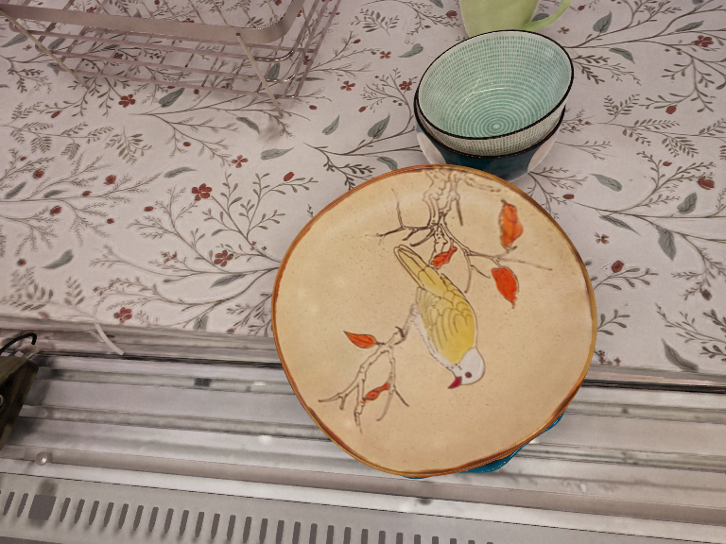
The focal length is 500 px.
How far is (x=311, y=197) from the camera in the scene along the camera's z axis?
1.451ft

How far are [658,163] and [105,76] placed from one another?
1.745ft

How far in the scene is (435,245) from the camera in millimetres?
342

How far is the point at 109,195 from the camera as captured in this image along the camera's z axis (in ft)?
1.55

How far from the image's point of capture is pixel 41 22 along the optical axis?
61.4 cm

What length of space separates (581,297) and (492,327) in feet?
0.18

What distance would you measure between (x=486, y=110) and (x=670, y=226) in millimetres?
172

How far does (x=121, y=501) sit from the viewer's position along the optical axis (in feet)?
1.13

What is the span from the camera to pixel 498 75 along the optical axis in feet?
1.35

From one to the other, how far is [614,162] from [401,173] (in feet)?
0.66

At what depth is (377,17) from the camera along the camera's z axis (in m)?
0.54

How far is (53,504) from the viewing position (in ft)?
1.14

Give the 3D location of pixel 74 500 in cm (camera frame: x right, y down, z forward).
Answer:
(-20.2, 15.9, 34.8)

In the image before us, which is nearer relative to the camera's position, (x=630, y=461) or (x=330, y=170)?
(x=630, y=461)

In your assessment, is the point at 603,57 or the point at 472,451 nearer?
the point at 472,451

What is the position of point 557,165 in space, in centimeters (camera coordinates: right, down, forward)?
(16.6, -9.1, 42.5)
